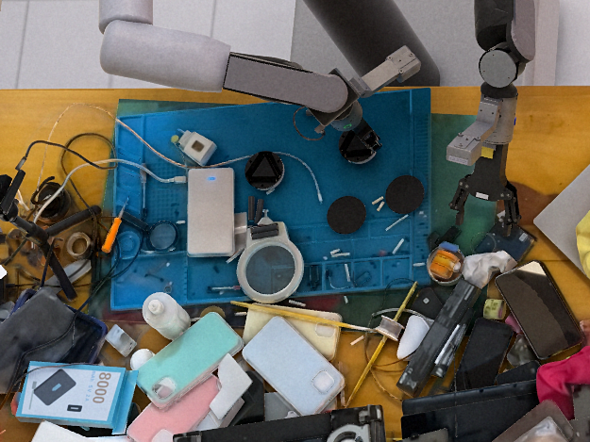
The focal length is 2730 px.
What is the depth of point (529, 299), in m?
4.34
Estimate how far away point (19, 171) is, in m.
4.30
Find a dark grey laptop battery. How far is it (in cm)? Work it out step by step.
Position in the image: (432, 361)
Opposite edges: (427, 332), (456, 349)
Apparent span = √((456 - 427)² + (349 - 332)²) = 34 px
True span ≈ 5.4 cm
Distance = focal length · true span / apparent span = 2730 · 5.4 / 34 = 433.6 cm
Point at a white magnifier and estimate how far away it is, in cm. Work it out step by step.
Position in the image: (274, 258)
Opposite edges: (261, 303), (282, 221)
Apparent span = √((282 - 261)² + (303 - 221)²) = 85 px
True span ≈ 14.0 cm
Distance = focal length · true span / apparent span = 2730 · 14.0 / 85 = 449.6 cm
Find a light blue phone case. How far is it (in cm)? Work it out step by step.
Position in the image: (287, 368)
Opposite edges: (274, 388), (314, 346)
Apparent span = √((314 - 274)² + (388 - 346)²) = 58 px
True span ≈ 9.2 cm
Distance = focal length · true span / apparent span = 2730 · 9.2 / 58 = 433.0 cm
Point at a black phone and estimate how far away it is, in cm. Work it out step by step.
Position in the image: (540, 330)
Opposite edges: (517, 322), (560, 297)
Apparent span = √((560 - 517)² + (322 - 297)²) = 50 px
True span ≈ 8.0 cm
Distance = focal length · true span / apparent span = 2730 · 8.0 / 50 = 436.8 cm
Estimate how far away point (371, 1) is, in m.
4.67
